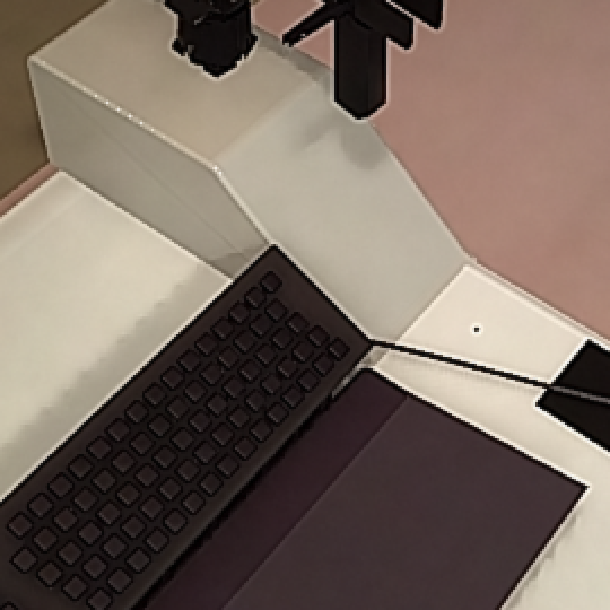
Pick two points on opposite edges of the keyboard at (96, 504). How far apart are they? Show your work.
Physical size ≈ 12.1 cm
Edge pixels: (49, 455), (167, 576)
Size in the image = √((167 - 49)² + (576 - 455)²) = 169 px
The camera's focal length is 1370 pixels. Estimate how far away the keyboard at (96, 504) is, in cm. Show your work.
Distance from the camera = focal length · physical size / size in the image = 1370 · 12.1 / 169 = 98.1 cm
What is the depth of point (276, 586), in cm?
100.5
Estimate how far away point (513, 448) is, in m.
1.081
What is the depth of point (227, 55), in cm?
117.2
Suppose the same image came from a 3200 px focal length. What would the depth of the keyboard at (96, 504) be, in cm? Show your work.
Distance from the camera = focal length · physical size / size in the image = 3200 · 12.1 / 169 = 229.1 cm
